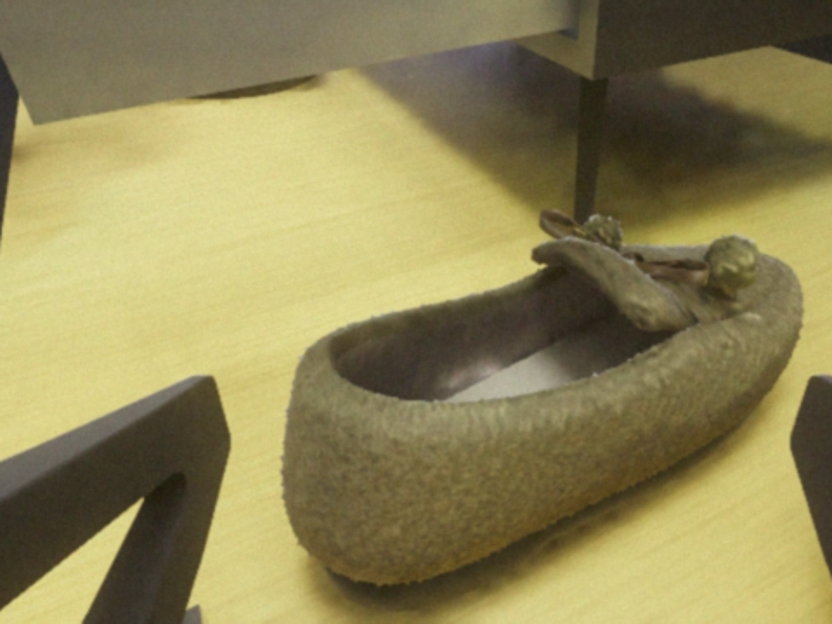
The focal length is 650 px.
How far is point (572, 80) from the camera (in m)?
0.678
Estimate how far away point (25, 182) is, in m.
0.487
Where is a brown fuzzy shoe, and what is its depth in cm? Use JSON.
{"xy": [501, 378], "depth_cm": 26.3}
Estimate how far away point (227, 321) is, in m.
0.347
